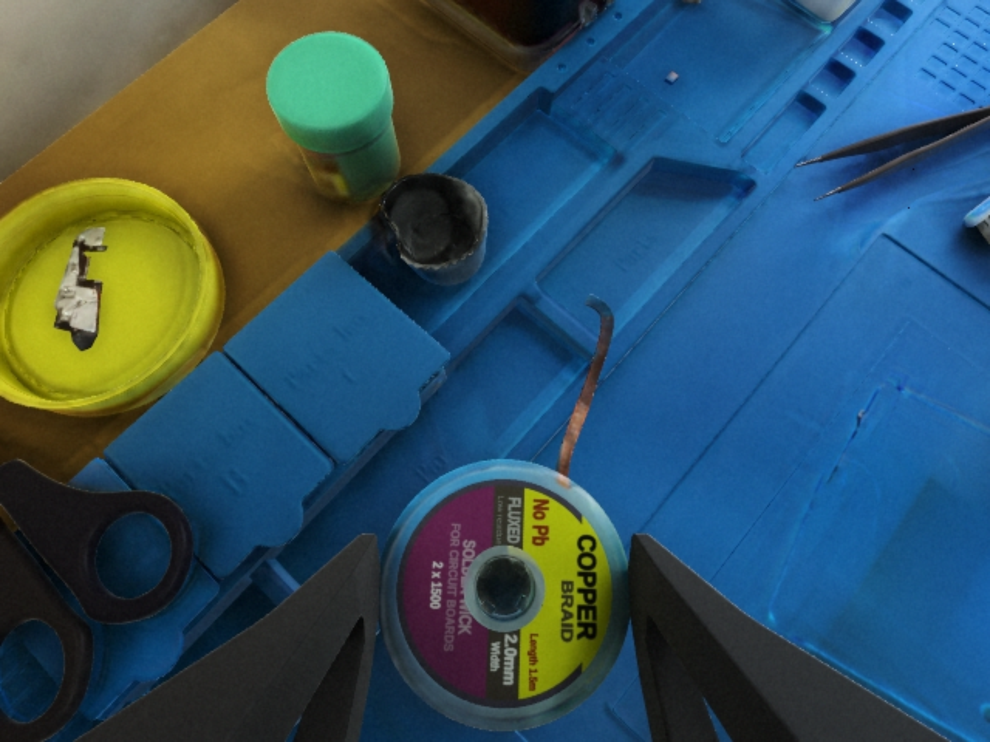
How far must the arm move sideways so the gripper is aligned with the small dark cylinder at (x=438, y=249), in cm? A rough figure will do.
Something like 2 centimeters to the left.
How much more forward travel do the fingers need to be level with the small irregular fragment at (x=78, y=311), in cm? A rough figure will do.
9 centimeters in the pointing direction.
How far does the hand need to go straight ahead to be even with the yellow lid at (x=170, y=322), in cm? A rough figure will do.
Estimated 9 centimeters.
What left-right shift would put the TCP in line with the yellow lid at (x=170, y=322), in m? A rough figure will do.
Looks like 0.10 meters to the left.
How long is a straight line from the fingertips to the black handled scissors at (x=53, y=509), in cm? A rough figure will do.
The black handled scissors at (x=53, y=509) is 12 centimeters away.
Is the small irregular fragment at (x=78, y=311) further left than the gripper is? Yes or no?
yes
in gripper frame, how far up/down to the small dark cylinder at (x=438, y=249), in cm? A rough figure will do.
For the arm to point straight at the small dark cylinder at (x=438, y=249), its up/down shift in the end effector's frame is 4 centimeters up.
